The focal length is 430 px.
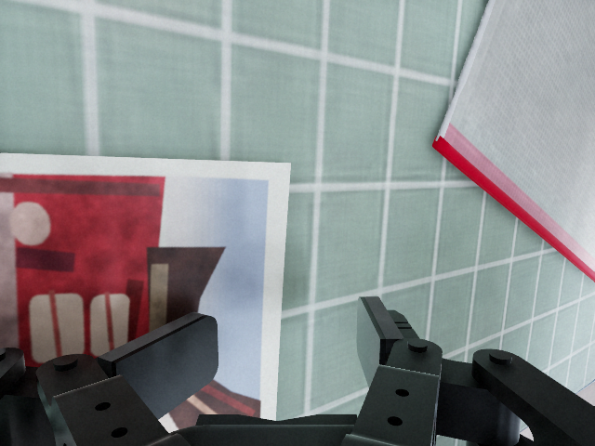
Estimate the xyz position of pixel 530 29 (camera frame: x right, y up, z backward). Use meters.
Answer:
(0.124, 0.103, -0.227)

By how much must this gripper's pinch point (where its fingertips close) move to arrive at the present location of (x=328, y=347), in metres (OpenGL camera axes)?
(0.018, -0.017, -0.031)

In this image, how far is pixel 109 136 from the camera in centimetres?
11.6

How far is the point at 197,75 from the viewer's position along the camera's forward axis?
0.128 metres

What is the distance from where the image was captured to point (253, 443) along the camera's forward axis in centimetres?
7.4

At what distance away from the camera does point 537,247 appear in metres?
0.282

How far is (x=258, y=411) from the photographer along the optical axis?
16.1 cm

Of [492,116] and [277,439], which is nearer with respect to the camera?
[277,439]

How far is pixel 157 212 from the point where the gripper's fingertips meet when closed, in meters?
0.059

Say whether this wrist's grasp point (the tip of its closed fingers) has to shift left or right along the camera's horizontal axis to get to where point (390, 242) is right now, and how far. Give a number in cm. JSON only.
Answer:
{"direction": "right", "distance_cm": 4.6}

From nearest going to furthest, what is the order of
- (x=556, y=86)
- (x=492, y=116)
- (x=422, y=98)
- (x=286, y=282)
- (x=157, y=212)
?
(x=157, y=212) → (x=286, y=282) → (x=422, y=98) → (x=492, y=116) → (x=556, y=86)

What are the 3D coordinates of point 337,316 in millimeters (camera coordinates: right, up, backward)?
(17, -39, -180)

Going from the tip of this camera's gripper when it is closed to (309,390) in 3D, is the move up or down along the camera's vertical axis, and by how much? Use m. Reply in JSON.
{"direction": "down", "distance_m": 0.034}

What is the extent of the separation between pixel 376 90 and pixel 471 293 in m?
0.134

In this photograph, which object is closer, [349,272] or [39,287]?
[39,287]

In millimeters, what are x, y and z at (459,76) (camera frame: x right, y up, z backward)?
(76, 68, -200)

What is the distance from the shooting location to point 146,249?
4.95 inches

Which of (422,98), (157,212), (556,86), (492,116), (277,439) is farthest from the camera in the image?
(556,86)

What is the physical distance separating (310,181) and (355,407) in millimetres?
110

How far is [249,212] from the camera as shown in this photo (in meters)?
0.144

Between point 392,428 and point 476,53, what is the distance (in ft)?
0.623

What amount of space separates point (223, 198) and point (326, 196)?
0.149 feet

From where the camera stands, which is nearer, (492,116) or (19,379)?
(19,379)

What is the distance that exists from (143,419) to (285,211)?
3.63 inches

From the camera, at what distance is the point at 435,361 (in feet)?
0.331

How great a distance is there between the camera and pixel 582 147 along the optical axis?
0.289m

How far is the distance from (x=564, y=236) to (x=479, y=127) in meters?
0.139
